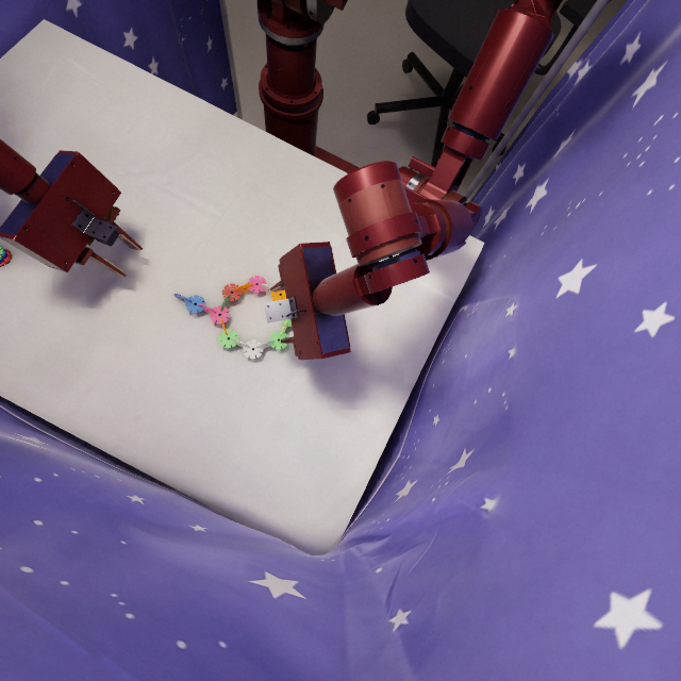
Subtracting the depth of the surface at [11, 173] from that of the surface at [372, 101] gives 1328 mm.
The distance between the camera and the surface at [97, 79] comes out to 763 mm.
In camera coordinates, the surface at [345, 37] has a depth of 1857 mm.
